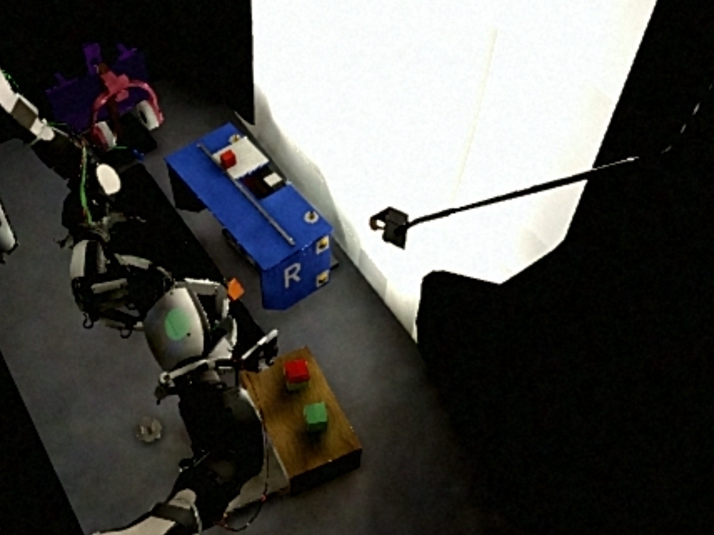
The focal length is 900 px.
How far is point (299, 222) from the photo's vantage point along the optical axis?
53.07 inches

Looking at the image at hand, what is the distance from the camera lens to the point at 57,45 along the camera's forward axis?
1.91 m

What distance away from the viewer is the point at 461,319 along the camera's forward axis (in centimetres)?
127.6

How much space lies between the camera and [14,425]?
7.017 ft

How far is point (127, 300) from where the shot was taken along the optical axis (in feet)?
4.17

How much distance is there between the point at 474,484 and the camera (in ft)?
4.36

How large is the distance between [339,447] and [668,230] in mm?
593

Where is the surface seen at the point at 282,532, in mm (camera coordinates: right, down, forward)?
(-106, 377, 1269)

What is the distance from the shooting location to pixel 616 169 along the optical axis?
0.80 metres

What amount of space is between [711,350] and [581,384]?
24.9 centimetres

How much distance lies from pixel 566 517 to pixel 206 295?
596 millimetres

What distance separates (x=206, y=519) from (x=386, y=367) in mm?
586

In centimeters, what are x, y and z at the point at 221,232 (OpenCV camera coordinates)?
(-24.2, -6.2, 157.7)

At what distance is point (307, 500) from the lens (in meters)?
1.30
